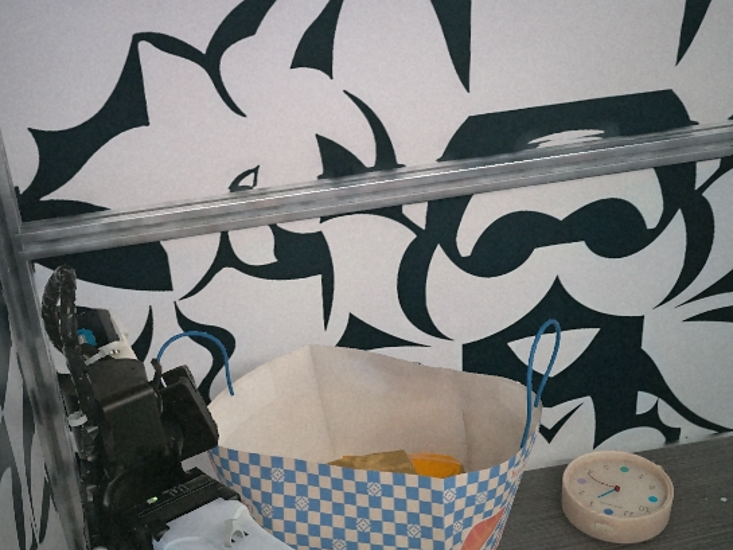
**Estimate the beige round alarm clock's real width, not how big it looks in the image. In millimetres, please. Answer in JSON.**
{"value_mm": 122}

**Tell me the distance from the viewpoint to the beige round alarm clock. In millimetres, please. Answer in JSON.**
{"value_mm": 1132}

